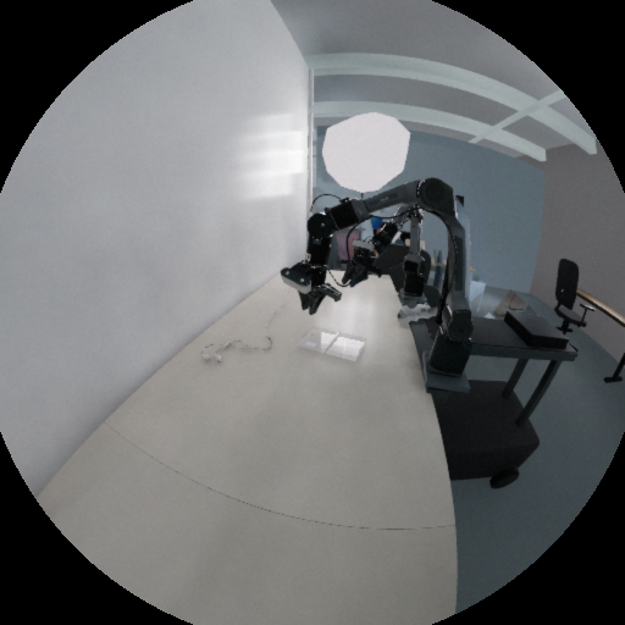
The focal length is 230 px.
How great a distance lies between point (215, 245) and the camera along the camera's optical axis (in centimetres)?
74.4

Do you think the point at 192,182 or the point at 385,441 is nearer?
the point at 385,441

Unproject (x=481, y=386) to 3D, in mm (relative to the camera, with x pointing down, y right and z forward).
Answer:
(421, 965, 1020)

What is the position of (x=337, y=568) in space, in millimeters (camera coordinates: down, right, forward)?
(330, 32, 162)

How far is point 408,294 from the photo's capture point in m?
1.016

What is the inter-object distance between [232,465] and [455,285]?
550 millimetres

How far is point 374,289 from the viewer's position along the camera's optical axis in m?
1.151

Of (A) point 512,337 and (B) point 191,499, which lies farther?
(A) point 512,337

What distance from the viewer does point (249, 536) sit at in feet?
0.664

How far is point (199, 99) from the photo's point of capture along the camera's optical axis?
1.456 feet

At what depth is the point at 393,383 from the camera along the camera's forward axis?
0.513 m

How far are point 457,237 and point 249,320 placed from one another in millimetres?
703

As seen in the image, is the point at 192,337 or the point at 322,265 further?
the point at 192,337

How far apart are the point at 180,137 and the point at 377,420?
0.879 m

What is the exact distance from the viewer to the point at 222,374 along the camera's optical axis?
53.9cm

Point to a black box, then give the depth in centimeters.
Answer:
(523, 322), 66.0 centimeters

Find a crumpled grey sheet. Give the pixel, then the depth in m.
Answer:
(408,313), 0.851 m

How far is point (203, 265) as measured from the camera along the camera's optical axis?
2.278 ft

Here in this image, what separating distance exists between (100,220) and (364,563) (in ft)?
2.419

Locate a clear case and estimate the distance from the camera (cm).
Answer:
(349, 346), 66.8 cm
